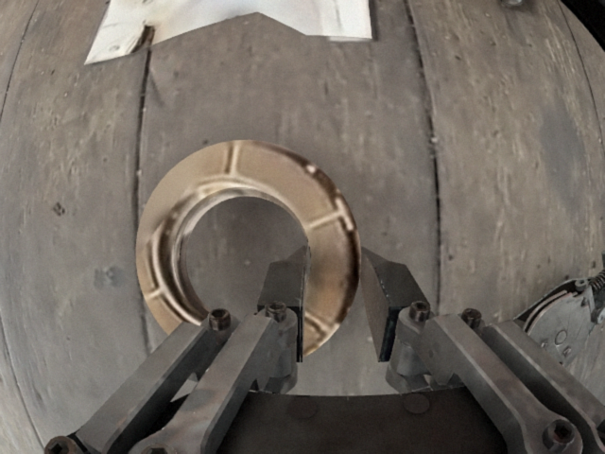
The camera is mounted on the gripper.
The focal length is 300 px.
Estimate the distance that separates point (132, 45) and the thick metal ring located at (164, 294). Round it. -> 7 inches.
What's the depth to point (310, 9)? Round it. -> 6 inches.
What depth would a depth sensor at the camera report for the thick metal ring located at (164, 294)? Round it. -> 5 inches.
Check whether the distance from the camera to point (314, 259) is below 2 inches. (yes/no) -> No.
